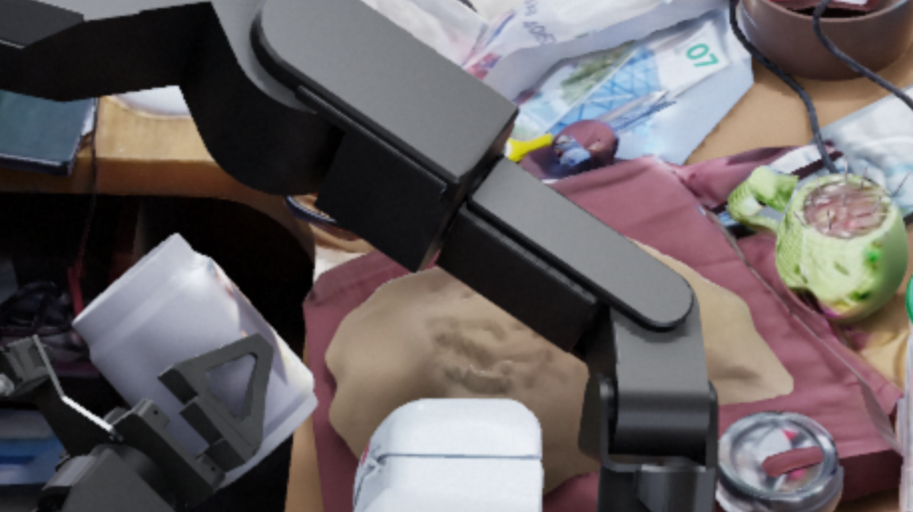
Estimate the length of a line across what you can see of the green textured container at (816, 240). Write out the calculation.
Actual size ≈ 8.9 cm
Edges: (815, 312), (818, 177)
Size in the image = √((818 − 815)² + (312 − 177)²) = 135 px
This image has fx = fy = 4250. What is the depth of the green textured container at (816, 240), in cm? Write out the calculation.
Depth = focal length × actual size ÷ size in the image = 4250 × 8.9 ÷ 135 = 280.2 cm
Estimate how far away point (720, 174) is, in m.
2.879
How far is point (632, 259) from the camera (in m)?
2.573
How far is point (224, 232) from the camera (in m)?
3.705
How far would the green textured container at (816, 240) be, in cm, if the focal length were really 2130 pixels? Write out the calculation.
Depth = focal length × actual size ÷ size in the image = 2130 × 8.9 ÷ 135 = 140.4 cm
